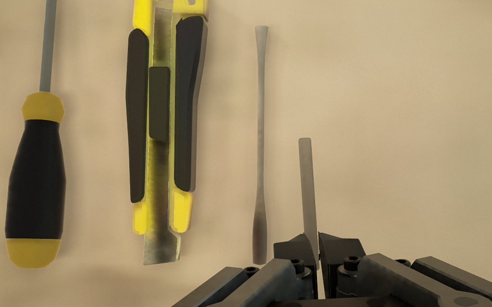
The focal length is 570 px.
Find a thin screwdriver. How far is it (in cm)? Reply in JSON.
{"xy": [257, 247], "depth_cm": 28.2}
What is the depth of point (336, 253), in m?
0.179
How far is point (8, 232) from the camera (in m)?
0.276
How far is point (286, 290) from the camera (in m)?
0.148
